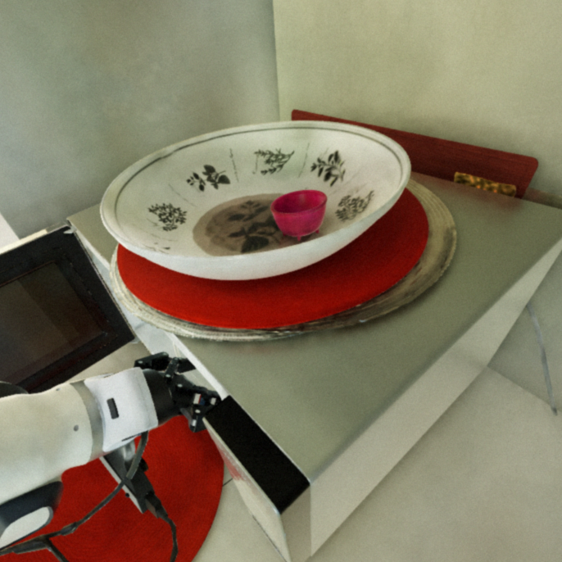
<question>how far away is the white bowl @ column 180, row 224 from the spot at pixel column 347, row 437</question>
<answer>32.1 centimeters.</answer>
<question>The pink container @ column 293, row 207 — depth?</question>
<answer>40.1 centimeters.</answer>
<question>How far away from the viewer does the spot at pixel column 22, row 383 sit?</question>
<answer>54.2 centimeters.</answer>
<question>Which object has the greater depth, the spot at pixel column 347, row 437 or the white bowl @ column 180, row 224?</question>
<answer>The white bowl @ column 180, row 224.</answer>
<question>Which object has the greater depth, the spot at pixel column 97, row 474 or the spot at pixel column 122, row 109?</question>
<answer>The spot at pixel column 122, row 109.</answer>
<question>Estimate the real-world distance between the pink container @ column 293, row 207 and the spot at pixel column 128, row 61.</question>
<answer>39.4 centimeters.</answer>
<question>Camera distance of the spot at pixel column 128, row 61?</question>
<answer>55.6 centimeters.</answer>
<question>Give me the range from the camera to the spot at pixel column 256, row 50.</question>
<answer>68.6 centimeters.</answer>
